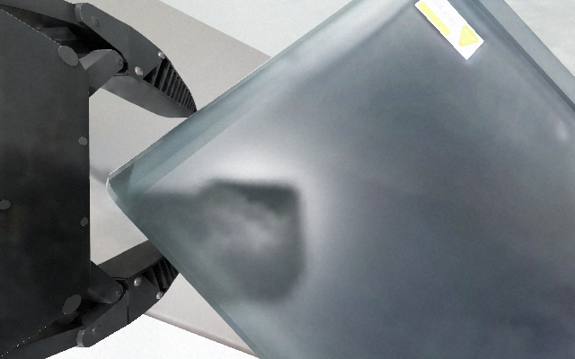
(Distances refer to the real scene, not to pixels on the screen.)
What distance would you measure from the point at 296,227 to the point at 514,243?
12.5cm

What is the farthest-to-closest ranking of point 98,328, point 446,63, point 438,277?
point 446,63
point 438,277
point 98,328

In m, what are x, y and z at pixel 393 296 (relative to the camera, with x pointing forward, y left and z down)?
(0.102, -0.051, 0.056)

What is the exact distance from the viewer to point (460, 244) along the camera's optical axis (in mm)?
113

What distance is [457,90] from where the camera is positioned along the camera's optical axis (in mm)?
129

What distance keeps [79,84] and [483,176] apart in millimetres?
186

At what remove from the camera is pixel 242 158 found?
0.099m

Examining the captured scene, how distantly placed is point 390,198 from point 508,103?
4.23 inches

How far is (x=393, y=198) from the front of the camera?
0.360 ft

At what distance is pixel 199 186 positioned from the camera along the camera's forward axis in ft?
0.308

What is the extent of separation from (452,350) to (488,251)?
53mm

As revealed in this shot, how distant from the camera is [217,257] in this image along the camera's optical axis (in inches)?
3.57

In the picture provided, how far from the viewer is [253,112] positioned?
10.4 centimetres

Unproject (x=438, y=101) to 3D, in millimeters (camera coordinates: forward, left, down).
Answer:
(125, -89, -46)

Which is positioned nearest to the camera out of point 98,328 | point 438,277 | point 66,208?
point 66,208

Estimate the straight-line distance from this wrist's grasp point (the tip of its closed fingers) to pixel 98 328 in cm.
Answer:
11.1

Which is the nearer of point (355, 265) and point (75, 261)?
point (75, 261)

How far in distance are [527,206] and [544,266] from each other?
0.109ft

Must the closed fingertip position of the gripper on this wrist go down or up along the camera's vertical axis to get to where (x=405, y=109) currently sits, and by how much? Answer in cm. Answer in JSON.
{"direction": "up", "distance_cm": 3.6}

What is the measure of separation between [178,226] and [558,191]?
216mm

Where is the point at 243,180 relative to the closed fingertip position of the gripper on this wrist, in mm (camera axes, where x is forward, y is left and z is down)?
(-79, -57, 4)

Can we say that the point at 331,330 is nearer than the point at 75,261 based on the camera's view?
No

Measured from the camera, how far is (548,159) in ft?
0.439

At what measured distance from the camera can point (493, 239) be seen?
0.383ft

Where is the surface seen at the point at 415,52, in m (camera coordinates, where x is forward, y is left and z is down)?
(0.128, -0.077, -0.076)
